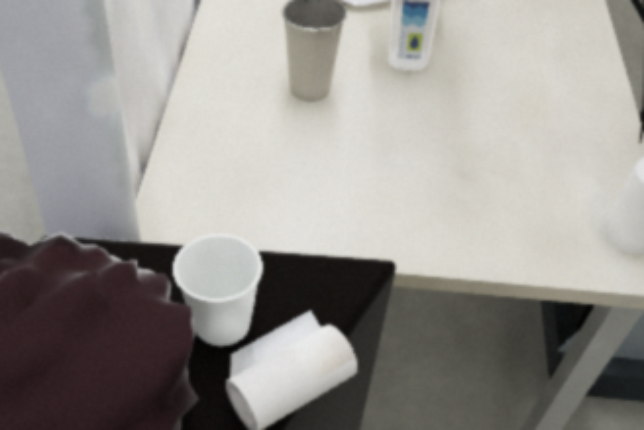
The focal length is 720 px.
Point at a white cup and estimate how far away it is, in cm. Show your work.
Pixel: (228, 285)
Edge pixels: (204, 235), (245, 335)
Size in the image = sqrt((245 - 204)^2 + (335 - 235)^2) = 108 px
True size: about 10.0 cm
Distance = focal length * true size / size in the image = 720 * 10.0 / 108 = 66.7 cm
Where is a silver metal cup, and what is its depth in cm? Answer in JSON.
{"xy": [315, 34], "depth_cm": 96.0}
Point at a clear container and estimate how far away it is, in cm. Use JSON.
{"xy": [407, 28], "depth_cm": 104.7}
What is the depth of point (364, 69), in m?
1.110
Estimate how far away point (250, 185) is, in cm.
95.3
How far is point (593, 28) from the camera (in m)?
1.188
